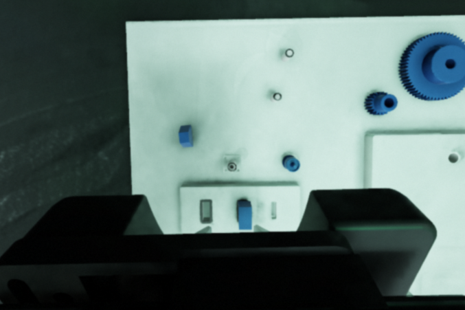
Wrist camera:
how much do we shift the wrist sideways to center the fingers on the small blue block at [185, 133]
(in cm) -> 4.1 centimetres left
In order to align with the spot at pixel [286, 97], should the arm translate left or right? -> right
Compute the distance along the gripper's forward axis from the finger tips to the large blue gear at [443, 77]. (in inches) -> ~3.7 inches
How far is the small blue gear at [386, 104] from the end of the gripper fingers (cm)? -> ~18.1 centimetres
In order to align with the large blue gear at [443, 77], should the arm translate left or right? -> right
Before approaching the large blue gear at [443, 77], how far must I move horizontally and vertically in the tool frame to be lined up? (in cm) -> 18.6 centimetres right, 7.9 centimetres up
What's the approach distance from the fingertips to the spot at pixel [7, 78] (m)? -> ~0.124 metres
